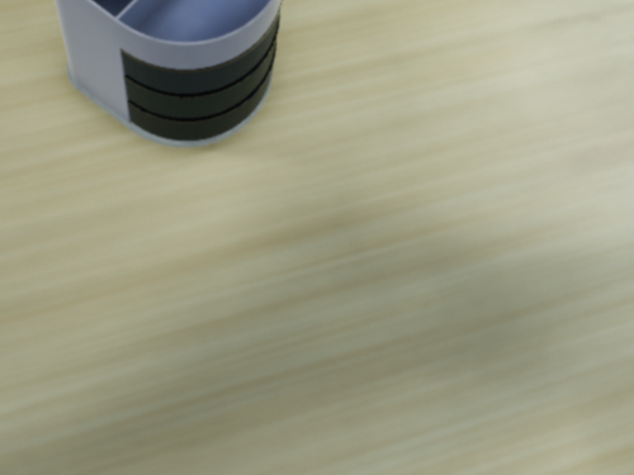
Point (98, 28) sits 43 centimeters from the camera.
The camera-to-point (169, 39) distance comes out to 44 centimeters.
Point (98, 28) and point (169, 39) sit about 3 centimeters from each other.
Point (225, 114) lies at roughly 49 centimeters from the camera.
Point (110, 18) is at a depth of 42 centimeters.
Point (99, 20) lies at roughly 43 centimeters from the camera.
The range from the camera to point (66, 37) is 47 centimeters.
